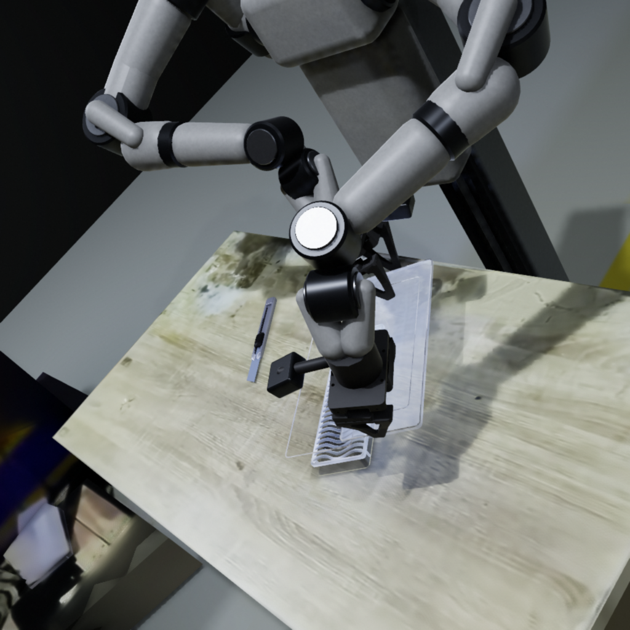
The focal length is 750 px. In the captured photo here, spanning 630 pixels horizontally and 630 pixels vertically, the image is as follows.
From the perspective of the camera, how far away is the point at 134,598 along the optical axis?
6.704 ft

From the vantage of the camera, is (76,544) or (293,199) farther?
(76,544)

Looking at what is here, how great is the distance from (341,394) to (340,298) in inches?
4.98

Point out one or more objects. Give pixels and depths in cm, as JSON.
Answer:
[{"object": "silver box cutter", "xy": [266, 317], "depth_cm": 138.1}]

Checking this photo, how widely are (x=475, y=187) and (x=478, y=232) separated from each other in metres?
0.135

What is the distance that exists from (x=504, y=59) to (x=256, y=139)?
0.344 metres

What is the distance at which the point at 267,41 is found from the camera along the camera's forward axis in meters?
1.106

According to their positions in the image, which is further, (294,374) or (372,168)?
(294,374)

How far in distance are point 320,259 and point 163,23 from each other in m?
0.537

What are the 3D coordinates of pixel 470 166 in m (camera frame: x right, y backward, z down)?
(0.274, -1.324, -0.261)

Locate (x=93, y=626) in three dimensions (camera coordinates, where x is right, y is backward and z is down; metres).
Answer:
(-0.594, -2.016, 0.834)

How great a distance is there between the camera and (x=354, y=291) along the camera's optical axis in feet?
2.533

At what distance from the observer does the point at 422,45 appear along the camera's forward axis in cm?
119.3

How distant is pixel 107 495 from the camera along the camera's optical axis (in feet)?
7.544

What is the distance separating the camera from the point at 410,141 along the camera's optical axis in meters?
0.752

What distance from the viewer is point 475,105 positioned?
0.740 m

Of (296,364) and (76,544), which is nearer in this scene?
(296,364)

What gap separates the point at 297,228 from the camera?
769 mm
